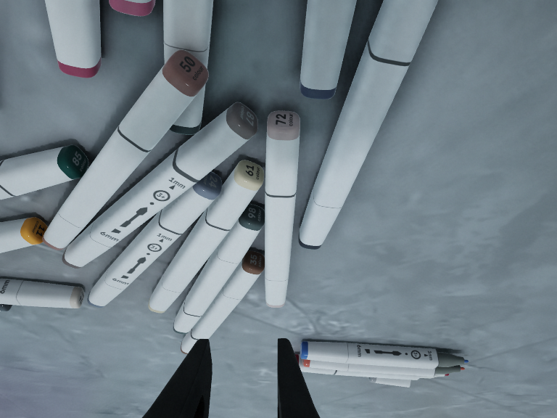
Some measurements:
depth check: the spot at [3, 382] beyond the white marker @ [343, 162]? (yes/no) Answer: Yes
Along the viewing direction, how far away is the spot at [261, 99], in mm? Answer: 170 millimeters from the camera.
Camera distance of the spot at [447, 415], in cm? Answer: It's 53.5 centimeters away.
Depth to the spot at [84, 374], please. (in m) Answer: It's 0.447 meters away.
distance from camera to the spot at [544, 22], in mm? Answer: I'd say 143 millimeters.
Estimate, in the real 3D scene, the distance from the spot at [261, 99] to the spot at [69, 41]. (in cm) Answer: 6.9 centimeters or so.
